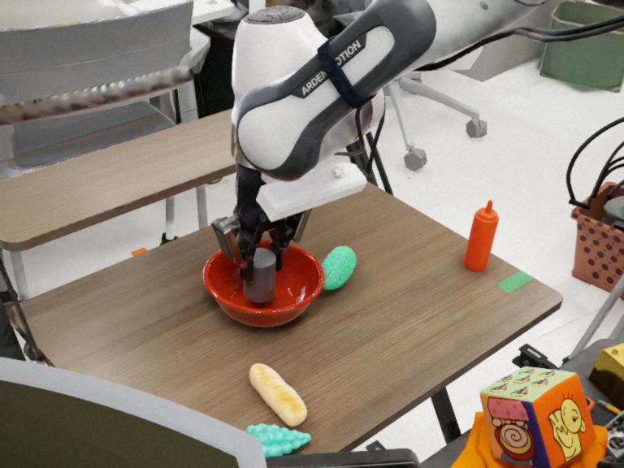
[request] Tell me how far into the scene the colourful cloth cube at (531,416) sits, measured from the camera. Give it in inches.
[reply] It's roughly 33 inches from the lens.
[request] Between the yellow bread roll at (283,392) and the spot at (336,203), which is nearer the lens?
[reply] The yellow bread roll at (283,392) is nearer the lens.
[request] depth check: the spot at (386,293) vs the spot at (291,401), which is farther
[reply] the spot at (386,293)
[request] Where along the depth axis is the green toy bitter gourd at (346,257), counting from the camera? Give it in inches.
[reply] Looks like 46 inches.
